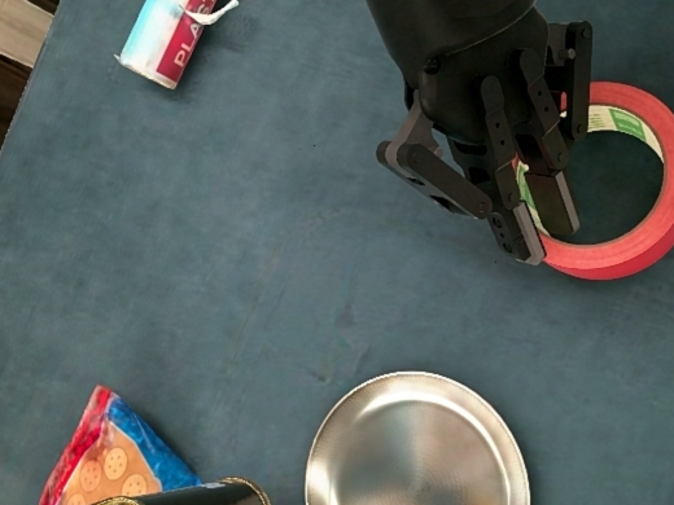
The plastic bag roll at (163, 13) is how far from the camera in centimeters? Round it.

about 57 cm

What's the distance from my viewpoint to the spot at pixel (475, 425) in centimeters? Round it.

about 47 cm

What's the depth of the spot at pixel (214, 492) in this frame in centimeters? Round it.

about 38 cm

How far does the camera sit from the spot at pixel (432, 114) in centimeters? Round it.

about 36 cm

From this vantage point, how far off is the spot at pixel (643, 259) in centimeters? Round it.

about 42 cm

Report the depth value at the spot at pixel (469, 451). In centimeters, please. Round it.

about 47 cm

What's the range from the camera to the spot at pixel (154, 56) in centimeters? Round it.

about 57 cm

